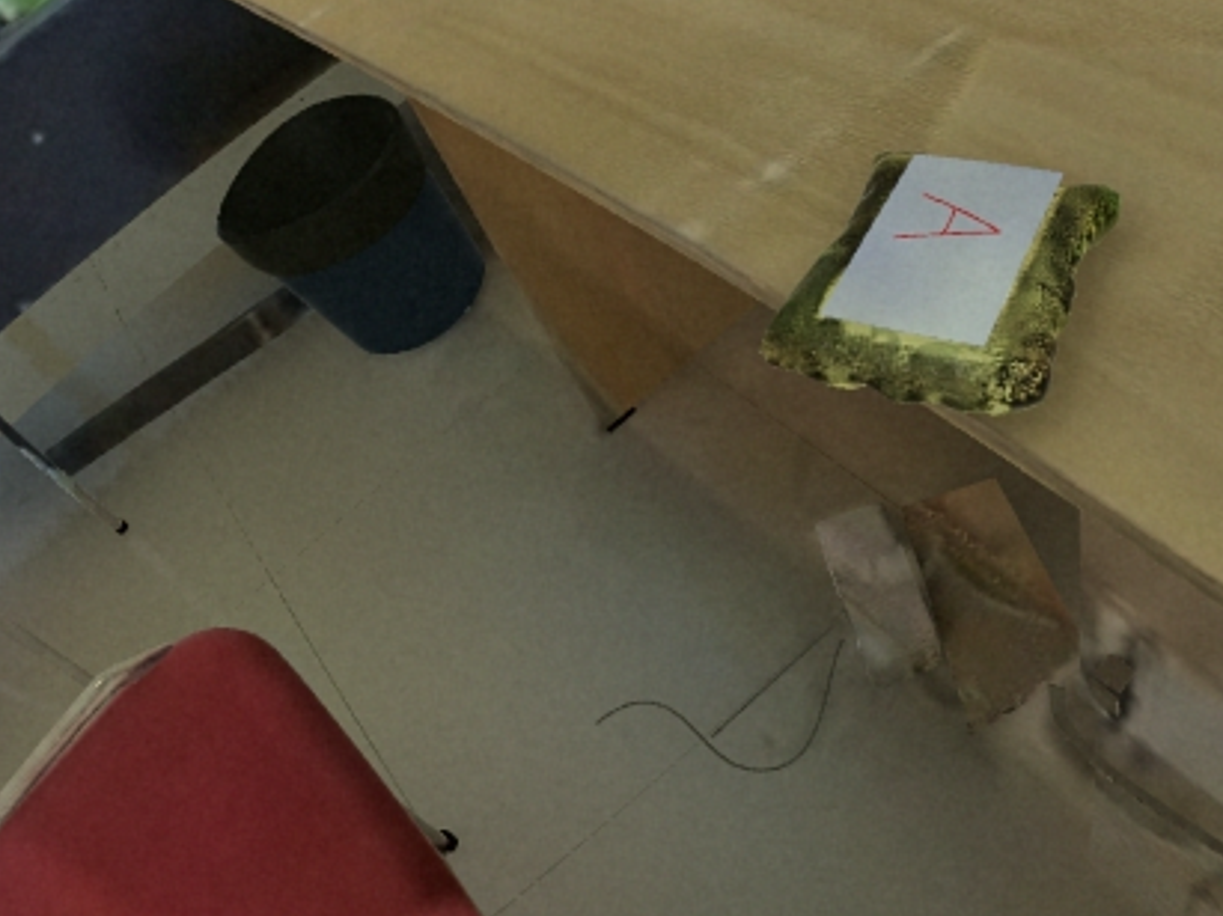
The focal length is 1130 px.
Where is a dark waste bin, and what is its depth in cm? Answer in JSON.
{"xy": [391, 221], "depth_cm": 148.2}
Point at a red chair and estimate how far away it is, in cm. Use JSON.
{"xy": [221, 875], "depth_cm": 64.0}
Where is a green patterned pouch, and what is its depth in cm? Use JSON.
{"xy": [962, 322], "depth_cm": 29.2}
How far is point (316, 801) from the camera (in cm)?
65.1
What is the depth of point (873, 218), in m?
0.332
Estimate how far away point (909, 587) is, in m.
1.049
